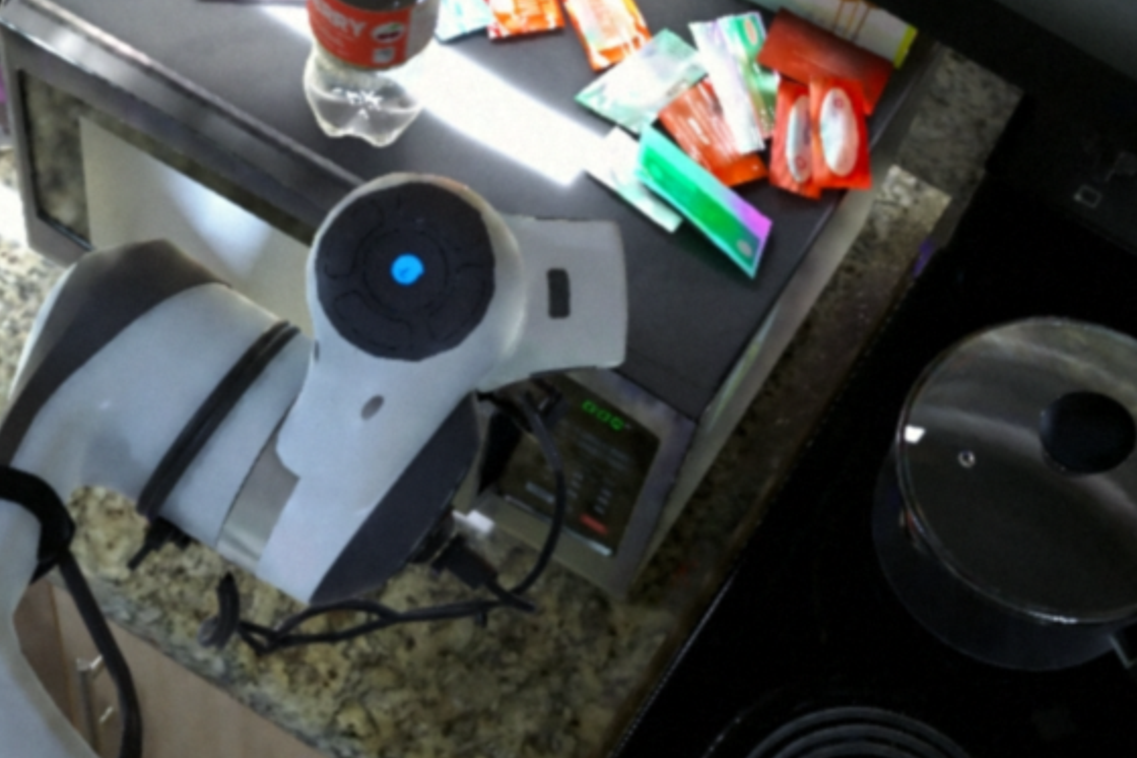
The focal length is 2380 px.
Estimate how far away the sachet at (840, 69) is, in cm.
140.6
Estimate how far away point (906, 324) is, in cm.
159.8
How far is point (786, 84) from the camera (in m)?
1.385
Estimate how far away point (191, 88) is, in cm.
137.6
